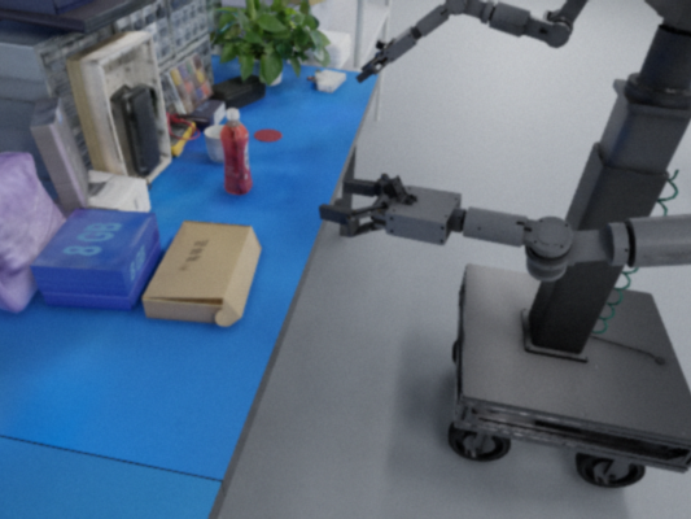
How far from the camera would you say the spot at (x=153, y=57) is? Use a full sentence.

The image puts the spot at (x=153, y=57) at a depth of 4.3ft.

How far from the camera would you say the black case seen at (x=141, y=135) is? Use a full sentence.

The camera sees the black case seen at (x=141, y=135) at a depth of 4.3ft.

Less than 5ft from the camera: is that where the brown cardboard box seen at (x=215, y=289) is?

Yep.

